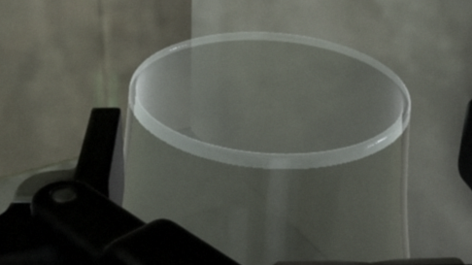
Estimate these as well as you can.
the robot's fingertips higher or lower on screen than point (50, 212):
higher
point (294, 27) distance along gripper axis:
80 millimeters
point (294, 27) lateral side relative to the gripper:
right
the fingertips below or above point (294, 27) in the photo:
below
